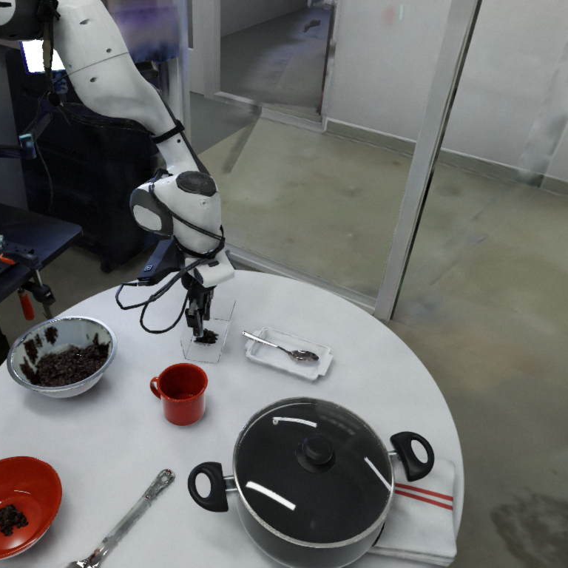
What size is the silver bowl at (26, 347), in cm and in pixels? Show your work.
True size ≈ 19.7 cm
Opposite edges: (7, 356), (114, 356)
Apparent size = 114 - 7 = 107 px
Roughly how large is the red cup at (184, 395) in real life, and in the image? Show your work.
True size ≈ 11.3 cm
Opposite edges: (170, 366), (197, 420)
Apparent size = sqrt((197 - 170)^2 + (420 - 366)^2) = 60 px
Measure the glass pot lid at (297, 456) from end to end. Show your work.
True size ≈ 24.3 cm
Opposite edges: (254, 413), (371, 530)
Apparent size = sqrt((371 - 254)^2 + (530 - 413)^2) = 165 px
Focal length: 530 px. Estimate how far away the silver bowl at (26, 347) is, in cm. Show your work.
Distance from the camera = focal length * true size / apparent size = 530 * 19.7 / 107 = 97.6 cm
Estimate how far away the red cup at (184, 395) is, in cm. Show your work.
Distance from the camera = focal length * true size / apparent size = 530 * 11.3 / 60 = 99.8 cm
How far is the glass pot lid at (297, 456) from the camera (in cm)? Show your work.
Distance from the camera = focal length * true size / apparent size = 530 * 24.3 / 165 = 78.1 cm
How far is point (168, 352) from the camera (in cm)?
113.2
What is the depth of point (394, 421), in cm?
102.2
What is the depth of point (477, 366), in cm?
216.4
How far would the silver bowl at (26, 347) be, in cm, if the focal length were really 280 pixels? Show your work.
Distance from the camera = focal length * true size / apparent size = 280 * 19.7 / 107 = 51.6 cm
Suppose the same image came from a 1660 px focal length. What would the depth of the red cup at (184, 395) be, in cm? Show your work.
Distance from the camera = focal length * true size / apparent size = 1660 * 11.3 / 60 = 312.6 cm
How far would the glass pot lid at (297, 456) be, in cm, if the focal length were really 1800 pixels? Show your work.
Distance from the camera = focal length * true size / apparent size = 1800 * 24.3 / 165 = 265.1 cm
